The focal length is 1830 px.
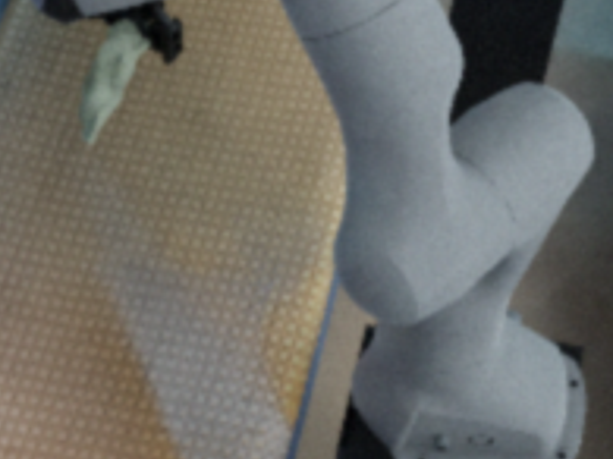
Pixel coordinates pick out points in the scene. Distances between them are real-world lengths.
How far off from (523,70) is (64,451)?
3.035 ft

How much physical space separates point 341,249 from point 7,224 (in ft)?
2.354

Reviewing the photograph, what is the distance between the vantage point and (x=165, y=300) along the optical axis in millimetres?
2042

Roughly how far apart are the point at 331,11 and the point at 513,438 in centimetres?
51.7

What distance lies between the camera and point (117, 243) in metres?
2.081

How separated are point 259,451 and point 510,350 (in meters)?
0.350

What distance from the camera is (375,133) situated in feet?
4.746

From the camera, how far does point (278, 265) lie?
2068mm

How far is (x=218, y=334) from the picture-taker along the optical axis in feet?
6.621

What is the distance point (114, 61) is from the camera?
207.5 cm

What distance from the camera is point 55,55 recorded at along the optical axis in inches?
87.66

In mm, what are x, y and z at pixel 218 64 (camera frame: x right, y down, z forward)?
(-107, -202, 2233)

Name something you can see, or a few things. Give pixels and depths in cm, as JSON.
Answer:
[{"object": "pale green cloth", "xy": [105, 99], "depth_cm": 206.9}]

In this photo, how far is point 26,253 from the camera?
2.067 meters

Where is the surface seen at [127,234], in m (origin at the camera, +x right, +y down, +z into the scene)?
(-0.205, 0.005, 2.088)
